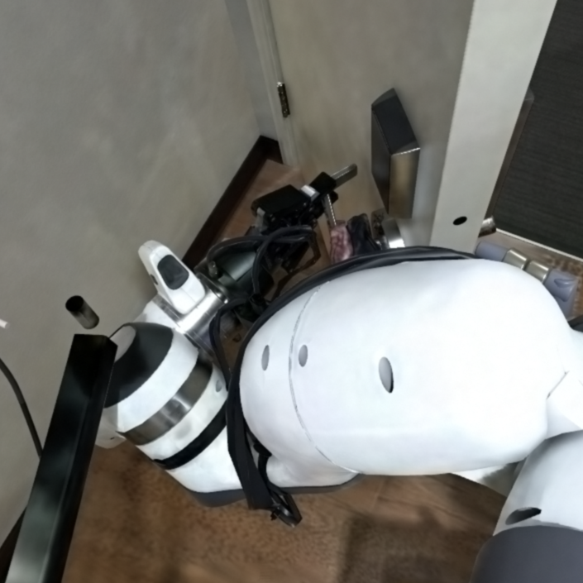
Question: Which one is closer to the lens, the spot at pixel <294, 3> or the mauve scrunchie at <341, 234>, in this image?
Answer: For the spot at pixel <294, 3> versus the mauve scrunchie at <341, 234>, closer to the camera is the mauve scrunchie at <341, 234>.

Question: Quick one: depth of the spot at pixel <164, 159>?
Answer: From the look of it, the spot at pixel <164, 159> is 139 cm from the camera.

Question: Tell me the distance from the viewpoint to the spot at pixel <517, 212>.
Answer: In camera coordinates, the spot at pixel <517, 212> has a depth of 168 cm.

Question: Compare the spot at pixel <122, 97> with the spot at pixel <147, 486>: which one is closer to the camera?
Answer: Looking at the spot at pixel <122, 97> and the spot at pixel <147, 486>, what sits nearer the lens is the spot at pixel <122, 97>.

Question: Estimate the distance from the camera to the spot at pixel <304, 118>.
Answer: The range from the camera to the spot at pixel <304, 118> is 124 cm.

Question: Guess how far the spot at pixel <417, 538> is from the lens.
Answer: In camera coordinates, the spot at pixel <417, 538> has a depth of 136 cm.

